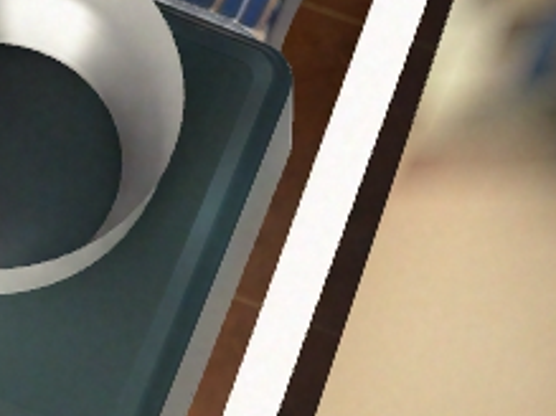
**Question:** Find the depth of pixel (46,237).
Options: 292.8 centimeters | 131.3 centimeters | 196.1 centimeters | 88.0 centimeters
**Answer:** 88.0 centimeters

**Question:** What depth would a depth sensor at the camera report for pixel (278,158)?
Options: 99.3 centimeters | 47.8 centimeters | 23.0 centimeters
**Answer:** 99.3 centimeters

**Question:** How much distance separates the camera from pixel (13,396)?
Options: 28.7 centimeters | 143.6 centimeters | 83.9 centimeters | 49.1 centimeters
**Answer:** 83.9 centimeters

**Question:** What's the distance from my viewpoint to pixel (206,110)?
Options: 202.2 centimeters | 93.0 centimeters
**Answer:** 93.0 centimeters

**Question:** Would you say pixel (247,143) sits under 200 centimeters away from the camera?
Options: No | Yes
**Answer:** Yes

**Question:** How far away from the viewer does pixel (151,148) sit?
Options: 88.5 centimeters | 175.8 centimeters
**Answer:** 88.5 centimeters

